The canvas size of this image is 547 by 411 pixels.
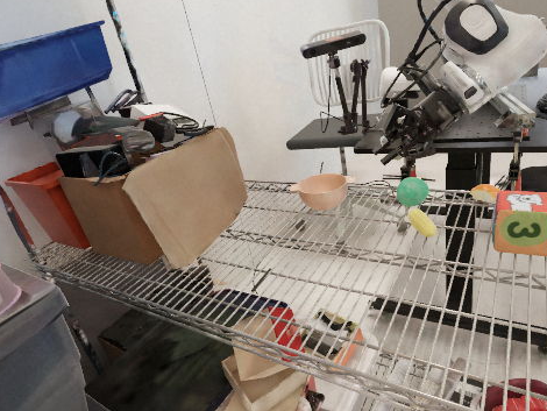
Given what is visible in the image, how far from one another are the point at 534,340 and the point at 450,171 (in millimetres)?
625

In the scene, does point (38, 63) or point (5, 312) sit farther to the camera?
point (38, 63)

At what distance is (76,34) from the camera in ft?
2.99

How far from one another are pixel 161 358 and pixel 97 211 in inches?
17.72

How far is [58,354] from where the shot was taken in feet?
1.61

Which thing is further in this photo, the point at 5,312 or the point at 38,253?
the point at 38,253

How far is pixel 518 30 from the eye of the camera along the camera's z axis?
0.64m

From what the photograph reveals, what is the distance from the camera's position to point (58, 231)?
3.114ft

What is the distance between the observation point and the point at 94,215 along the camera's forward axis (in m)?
0.82

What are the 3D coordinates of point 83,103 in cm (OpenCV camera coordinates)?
(-52.1, -28.0, 100.1)

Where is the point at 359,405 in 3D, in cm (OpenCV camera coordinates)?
(23.5, 54.9, 99.2)

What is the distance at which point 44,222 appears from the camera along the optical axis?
3.174 feet

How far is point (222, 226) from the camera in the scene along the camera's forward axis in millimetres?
856

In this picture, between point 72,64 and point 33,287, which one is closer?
point 33,287

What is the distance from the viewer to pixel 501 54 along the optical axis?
2.121ft

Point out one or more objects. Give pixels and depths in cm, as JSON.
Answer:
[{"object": "colourful fabric cube", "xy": [527, 222], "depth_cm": 55.4}, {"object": "cardboard box", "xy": [139, 228], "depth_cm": 76.8}, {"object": "peach bowl", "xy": [333, 185], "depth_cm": 92.0}, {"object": "blue plastic bin", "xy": [40, 63], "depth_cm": 86.0}]

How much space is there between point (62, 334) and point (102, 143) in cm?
69.1

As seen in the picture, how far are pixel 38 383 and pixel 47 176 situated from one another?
690 mm
